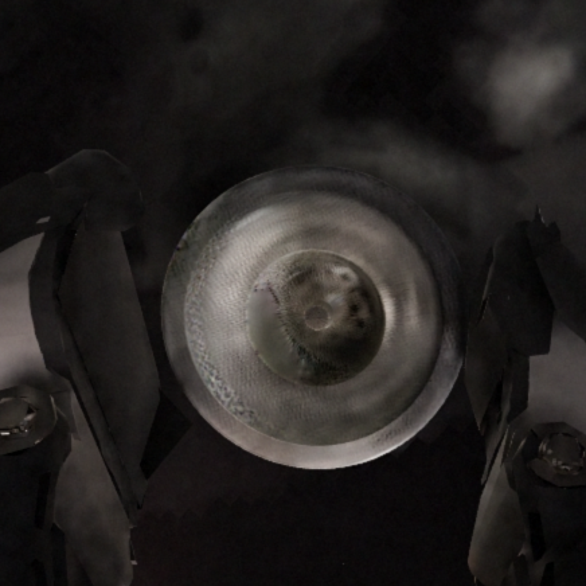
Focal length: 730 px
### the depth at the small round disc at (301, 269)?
14.2 cm

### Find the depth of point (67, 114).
15.2 cm

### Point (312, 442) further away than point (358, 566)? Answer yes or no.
no

